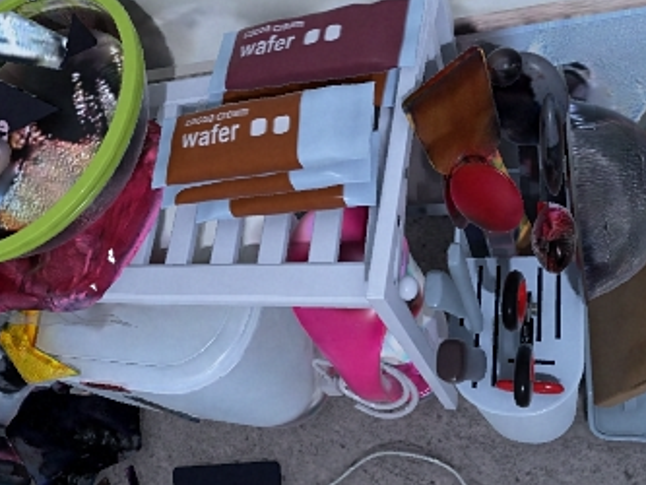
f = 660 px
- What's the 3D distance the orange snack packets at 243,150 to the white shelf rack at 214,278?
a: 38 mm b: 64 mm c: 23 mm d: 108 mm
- d
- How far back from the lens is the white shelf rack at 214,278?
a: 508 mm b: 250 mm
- a
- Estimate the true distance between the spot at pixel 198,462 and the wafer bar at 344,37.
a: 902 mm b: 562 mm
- b
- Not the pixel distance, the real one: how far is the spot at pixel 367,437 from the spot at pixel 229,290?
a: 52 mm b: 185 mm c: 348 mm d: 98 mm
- c
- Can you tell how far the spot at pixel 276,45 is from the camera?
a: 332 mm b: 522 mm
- b
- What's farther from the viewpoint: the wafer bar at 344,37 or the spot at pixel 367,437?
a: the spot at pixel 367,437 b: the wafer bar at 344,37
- a
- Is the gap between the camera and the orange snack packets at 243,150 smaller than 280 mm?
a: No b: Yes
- a
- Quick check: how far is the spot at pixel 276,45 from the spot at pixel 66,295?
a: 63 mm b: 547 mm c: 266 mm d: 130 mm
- c
